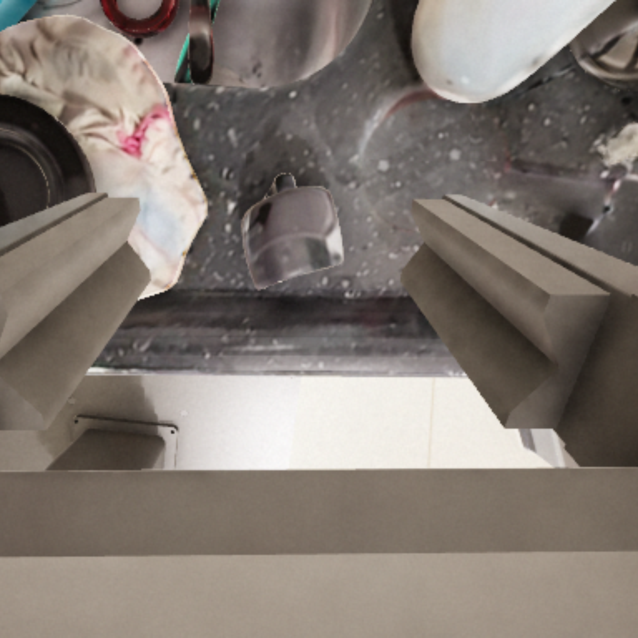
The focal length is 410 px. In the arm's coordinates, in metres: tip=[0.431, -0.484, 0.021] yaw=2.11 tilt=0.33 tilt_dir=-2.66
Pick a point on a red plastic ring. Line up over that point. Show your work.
Red plastic ring: pixel (120, 20)
Going straight down, the gripper lands at: (273, 240)
Gap right in the picture ≈ -0.108 m
Gap up in the picture ≈ 0.162 m
Picture right, in the arm's axes = (cos(yaw), sin(yaw)) = (cos(2.11), sin(2.11)) = (-0.513, 0.858)
Picture up, in the arm's axes = (-sin(yaw), cos(yaw)) = (-0.858, -0.513)
Move = gap right × picture right + gap up × picture up = -0.108 × (-0.513, 0.858) + 0.162 × (-0.858, -0.513) = (-0.084, -0.176) m
Goal = tip + move = (0.431, -0.484) + (-0.084, -0.176) = (0.347, -0.660) m
Length of the move = √((-0.084)² + (-0.176)²) = 0.195 m
Already lined up (within 0.02 m)? 0.195 ≥ 0.02, so no
